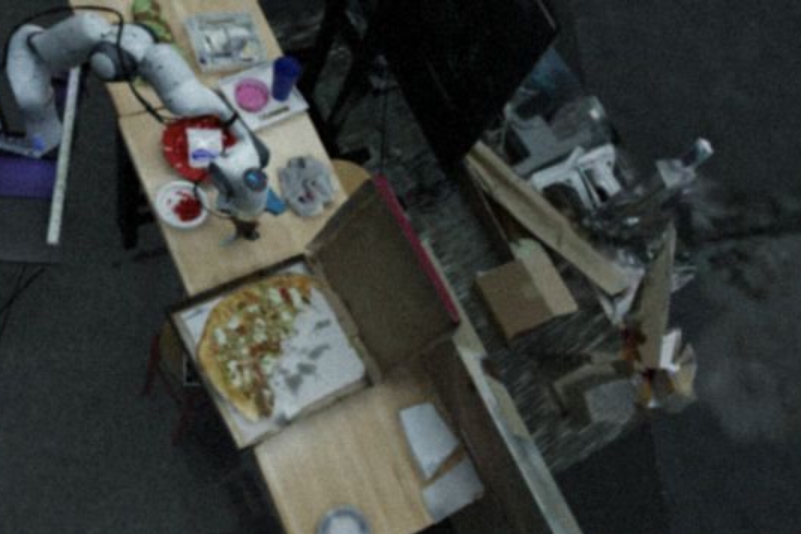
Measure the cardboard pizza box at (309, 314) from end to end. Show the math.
Actual size ≈ 75.3 cm
Opposite edges: (196, 376), (425, 252)
Apparent size = √((425 - 196)² + (376 - 252)²) = 260 px
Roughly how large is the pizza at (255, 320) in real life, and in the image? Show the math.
Actual size ≈ 39.8 cm
Opposite edges: (226, 400), (272, 277)
Apparent size = √((272 - 226)² + (400 - 277)²) = 131 px
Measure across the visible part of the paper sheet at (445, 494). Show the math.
Actual size ≈ 18.6 cm
Opposite edges: (427, 506), (476, 474)
Apparent size = √((476 - 427)² + (506 - 474)²) = 59 px
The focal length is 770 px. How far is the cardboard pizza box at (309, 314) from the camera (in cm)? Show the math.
Depth = focal length · actual size / apparent size = 770 · 75.3 / 260 = 223.0 cm
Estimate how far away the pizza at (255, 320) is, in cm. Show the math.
Depth = focal length · actual size / apparent size = 770 · 39.8 / 131 = 233.9 cm
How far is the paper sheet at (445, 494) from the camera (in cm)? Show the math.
Depth = focal length · actual size / apparent size = 770 · 18.6 / 59 = 242.7 cm
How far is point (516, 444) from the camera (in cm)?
202.8
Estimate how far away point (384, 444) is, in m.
2.290
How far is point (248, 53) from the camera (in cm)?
259.0
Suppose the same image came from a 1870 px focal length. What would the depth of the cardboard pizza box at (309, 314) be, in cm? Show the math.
Depth = focal length · actual size / apparent size = 1870 · 75.3 / 260 = 541.6 cm
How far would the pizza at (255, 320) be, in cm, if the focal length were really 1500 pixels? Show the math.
Depth = focal length · actual size / apparent size = 1500 · 39.8 / 131 = 455.7 cm
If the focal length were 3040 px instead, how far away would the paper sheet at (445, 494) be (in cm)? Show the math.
Depth = focal length · actual size / apparent size = 3040 · 18.6 / 59 = 958.4 cm
